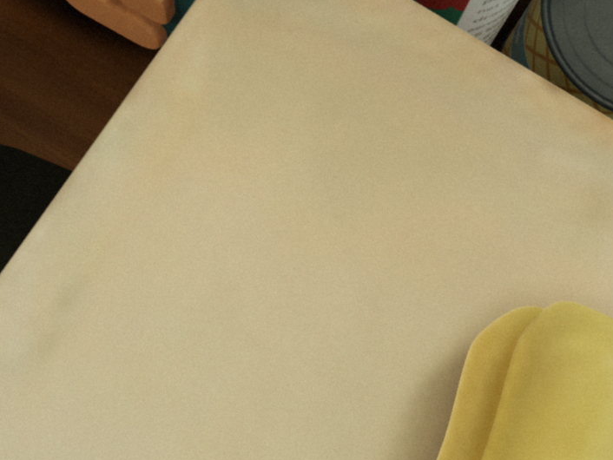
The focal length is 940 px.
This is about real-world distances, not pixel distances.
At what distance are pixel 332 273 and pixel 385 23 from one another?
0.060m

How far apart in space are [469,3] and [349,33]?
0.207 feet

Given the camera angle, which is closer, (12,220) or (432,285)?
(432,285)

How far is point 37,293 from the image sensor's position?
196 millimetres

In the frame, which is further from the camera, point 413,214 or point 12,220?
point 12,220

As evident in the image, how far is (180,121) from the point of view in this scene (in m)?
0.208

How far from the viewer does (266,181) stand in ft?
0.675

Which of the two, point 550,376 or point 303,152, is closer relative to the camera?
point 550,376

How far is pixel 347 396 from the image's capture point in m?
0.196

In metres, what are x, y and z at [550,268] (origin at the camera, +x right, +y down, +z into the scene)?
(0.054, 0.008, 0.206)

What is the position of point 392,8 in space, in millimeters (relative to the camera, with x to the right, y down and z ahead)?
(20, -51, 218)

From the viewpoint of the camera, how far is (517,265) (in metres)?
0.205

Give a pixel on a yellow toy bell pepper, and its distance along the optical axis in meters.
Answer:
[570,417], 0.155 meters

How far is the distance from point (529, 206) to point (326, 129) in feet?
0.158

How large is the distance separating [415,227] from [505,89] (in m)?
0.040

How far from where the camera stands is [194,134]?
0.680ft

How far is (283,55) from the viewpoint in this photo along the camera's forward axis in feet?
0.699

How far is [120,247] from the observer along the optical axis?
0.200 metres
